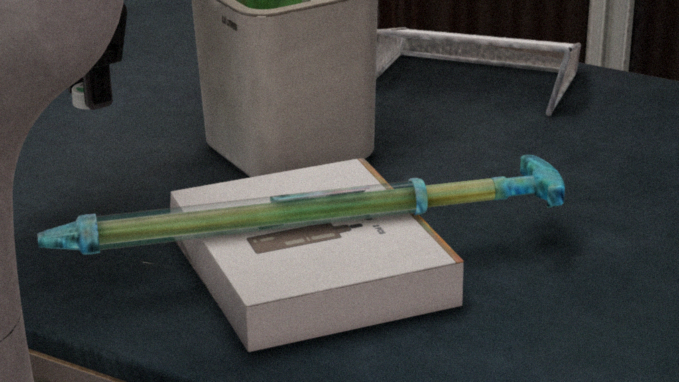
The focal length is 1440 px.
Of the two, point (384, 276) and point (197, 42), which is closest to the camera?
Point (384, 276)
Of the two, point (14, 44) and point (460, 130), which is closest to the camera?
Point (14, 44)
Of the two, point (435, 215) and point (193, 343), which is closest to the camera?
Point (193, 343)
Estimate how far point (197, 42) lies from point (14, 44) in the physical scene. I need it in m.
0.67 meters
